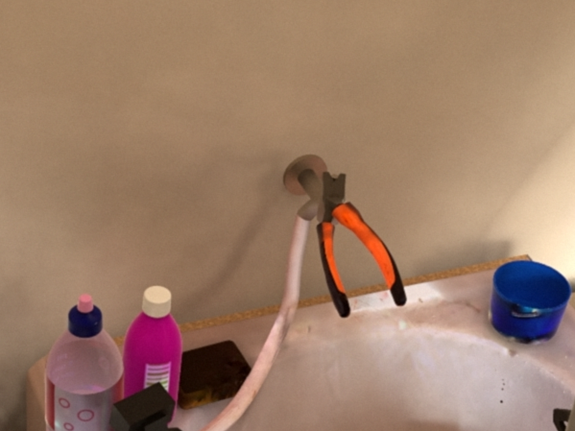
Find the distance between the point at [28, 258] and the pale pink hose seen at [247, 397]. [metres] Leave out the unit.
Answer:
0.29
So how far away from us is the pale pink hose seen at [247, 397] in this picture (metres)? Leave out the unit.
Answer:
1.64
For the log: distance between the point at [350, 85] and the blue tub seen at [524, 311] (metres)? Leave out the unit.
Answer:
0.36
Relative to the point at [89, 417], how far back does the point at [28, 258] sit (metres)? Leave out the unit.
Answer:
0.50
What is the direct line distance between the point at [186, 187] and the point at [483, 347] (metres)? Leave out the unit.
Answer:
0.43
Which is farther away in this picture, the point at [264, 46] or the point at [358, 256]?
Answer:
point at [358, 256]
